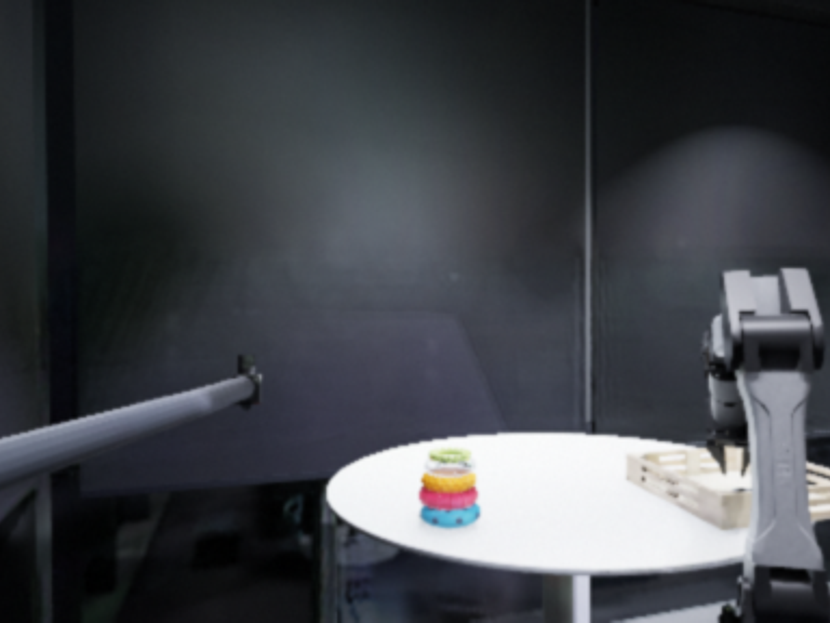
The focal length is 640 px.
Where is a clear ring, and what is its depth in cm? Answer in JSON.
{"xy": [457, 470], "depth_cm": 99.1}
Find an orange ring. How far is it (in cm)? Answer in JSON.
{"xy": [426, 481], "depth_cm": 100.5}
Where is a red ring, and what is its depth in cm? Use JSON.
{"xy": [457, 502], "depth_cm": 98.9}
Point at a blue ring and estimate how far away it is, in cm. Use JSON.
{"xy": [461, 520], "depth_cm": 98.4}
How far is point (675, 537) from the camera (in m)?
0.945
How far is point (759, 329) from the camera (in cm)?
68.3
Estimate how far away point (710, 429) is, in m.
1.029
